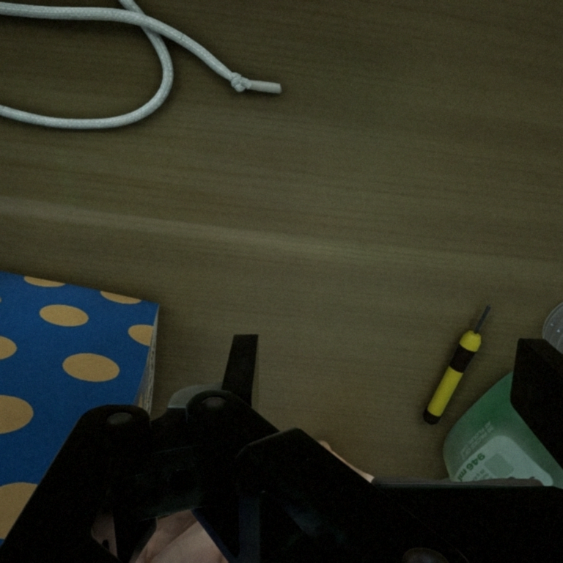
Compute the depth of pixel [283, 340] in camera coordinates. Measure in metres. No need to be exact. 0.41 metres.
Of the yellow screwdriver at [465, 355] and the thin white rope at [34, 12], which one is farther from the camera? The yellow screwdriver.
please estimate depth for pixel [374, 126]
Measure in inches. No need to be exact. 14 inches.
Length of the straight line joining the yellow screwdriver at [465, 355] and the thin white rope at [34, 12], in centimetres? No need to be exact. 35 centimetres.
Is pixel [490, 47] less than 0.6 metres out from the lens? Yes.
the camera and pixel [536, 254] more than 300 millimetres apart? Yes.
